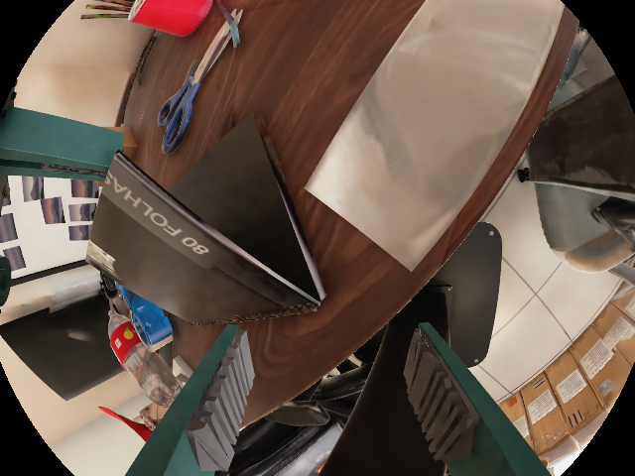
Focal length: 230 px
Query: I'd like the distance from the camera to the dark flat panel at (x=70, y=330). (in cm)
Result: 39.0
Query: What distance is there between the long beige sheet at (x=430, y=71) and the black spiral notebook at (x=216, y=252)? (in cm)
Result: 17.8
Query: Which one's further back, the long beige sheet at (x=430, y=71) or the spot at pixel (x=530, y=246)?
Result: spot at pixel (x=530, y=246)
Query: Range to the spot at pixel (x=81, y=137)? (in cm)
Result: 6.4
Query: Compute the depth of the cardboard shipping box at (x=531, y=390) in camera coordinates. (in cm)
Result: 69.7
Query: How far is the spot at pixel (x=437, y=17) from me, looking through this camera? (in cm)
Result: 10.0
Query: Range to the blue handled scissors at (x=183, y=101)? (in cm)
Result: 21.3
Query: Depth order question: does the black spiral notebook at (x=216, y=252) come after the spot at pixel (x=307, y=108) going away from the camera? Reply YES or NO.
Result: NO.
